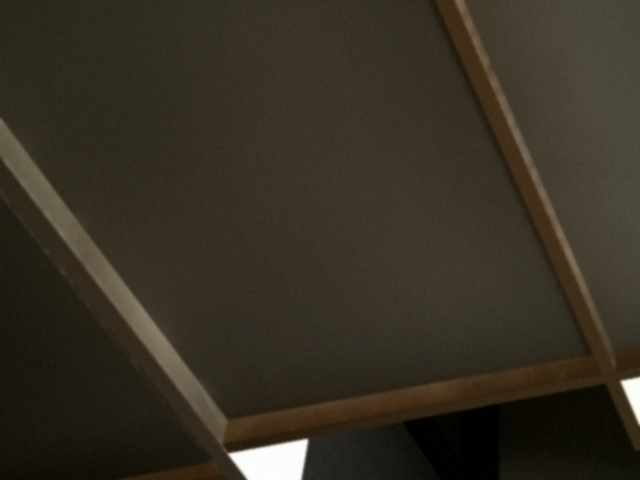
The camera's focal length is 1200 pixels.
range delta the spot at 367,391 minus the spot at 24,153 (millimetres): 102
distance from camera to the spot at 624,157 (millimetres): 624
the spot at 535,64 camera depth (millimetres): 593
